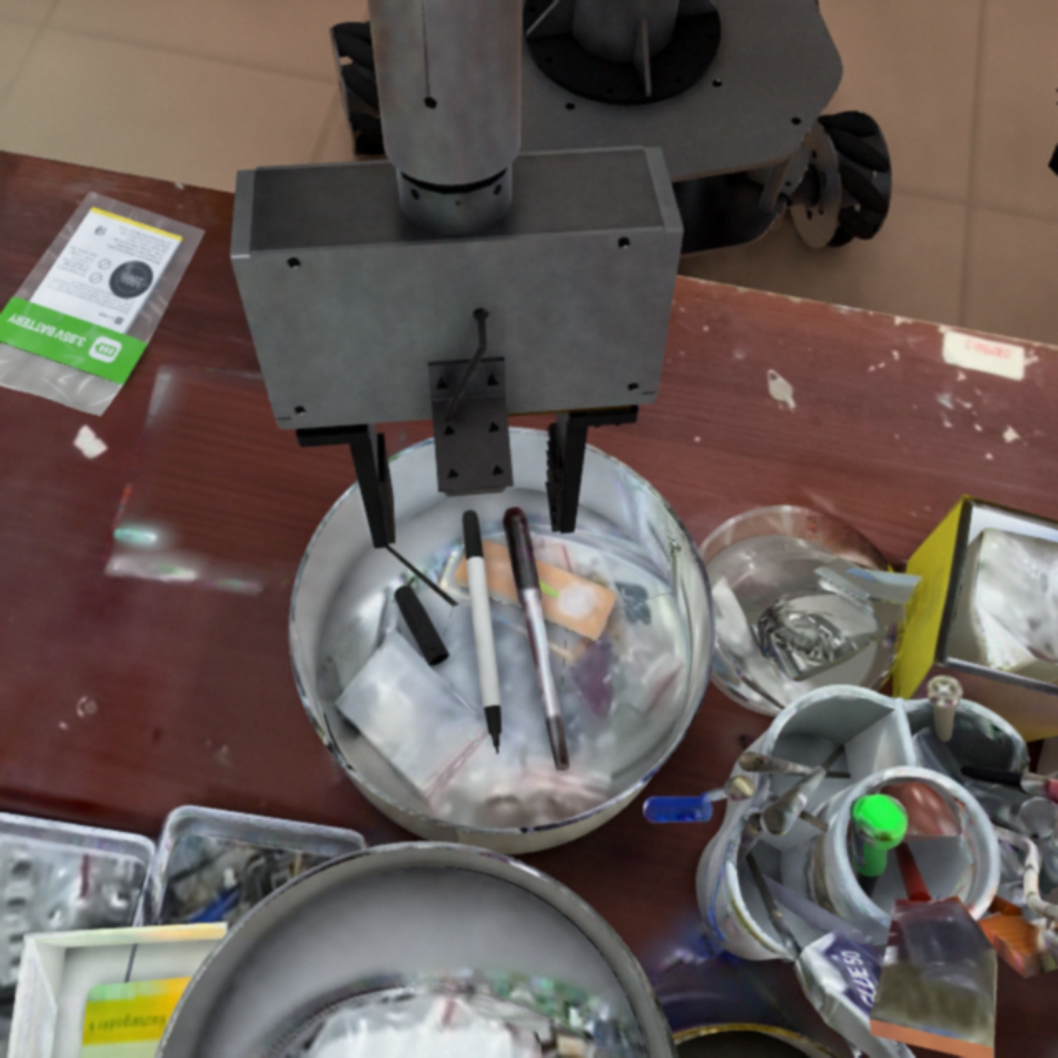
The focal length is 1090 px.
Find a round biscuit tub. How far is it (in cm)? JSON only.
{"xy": [617, 481], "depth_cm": 57.2}
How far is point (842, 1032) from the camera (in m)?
0.397
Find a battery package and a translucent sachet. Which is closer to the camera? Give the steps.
Battery package: at (102, 273), depth: about 68.9 cm
Translucent sachet: at (423, 723), depth: about 56.0 cm
Comparison: 56.0 < 68.9
Answer: translucent sachet
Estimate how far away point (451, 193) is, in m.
0.329
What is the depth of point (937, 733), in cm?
52.2
